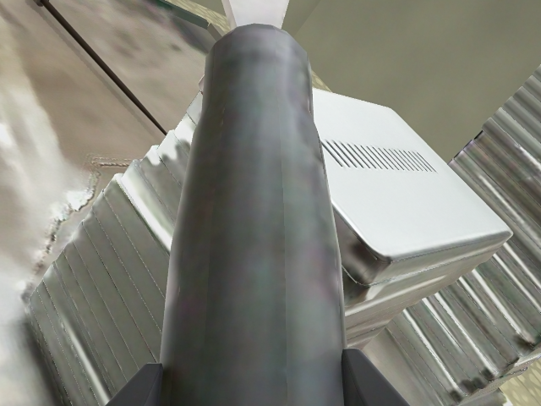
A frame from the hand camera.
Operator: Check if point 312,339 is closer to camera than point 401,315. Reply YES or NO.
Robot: YES.
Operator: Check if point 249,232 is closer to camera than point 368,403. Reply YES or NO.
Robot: NO.
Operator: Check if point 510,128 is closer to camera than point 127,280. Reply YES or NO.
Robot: NO.
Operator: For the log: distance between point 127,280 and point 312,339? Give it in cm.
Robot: 20.2 cm.
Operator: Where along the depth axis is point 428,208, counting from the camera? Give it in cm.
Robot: 30.2 cm.
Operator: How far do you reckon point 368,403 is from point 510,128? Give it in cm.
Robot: 53.1 cm.
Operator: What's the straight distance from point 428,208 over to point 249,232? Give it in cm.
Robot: 20.2 cm.
